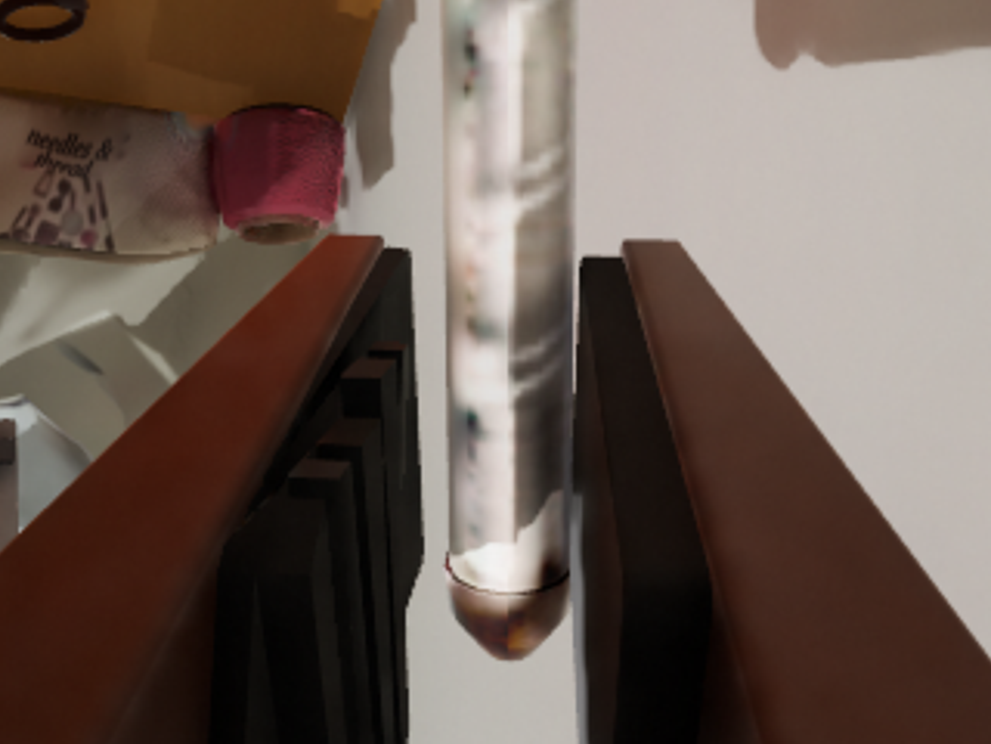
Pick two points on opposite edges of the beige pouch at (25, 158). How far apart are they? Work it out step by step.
Physical span ≈ 11.2 cm
Edges: (14, 253), (34, 90)
Span in the image = √((34 - 14)² + (253 - 90)²) = 164 px
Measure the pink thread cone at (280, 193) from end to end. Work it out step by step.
Physical span ≈ 10.6 cm
Edges: (280, 103), (280, 244)
Span in the image = 244 - 103 = 141 px
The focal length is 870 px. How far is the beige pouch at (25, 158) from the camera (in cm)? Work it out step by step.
Distance from the camera = focal length · physical span / span in the image = 870 · 11.2 / 164 = 59.4 cm
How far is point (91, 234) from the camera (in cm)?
56.0
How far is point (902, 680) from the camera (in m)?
0.02
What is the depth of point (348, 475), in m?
0.04
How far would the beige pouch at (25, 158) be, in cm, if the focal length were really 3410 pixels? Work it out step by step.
Distance from the camera = focal length · physical span / span in the image = 3410 · 11.2 / 164 = 232.9 cm
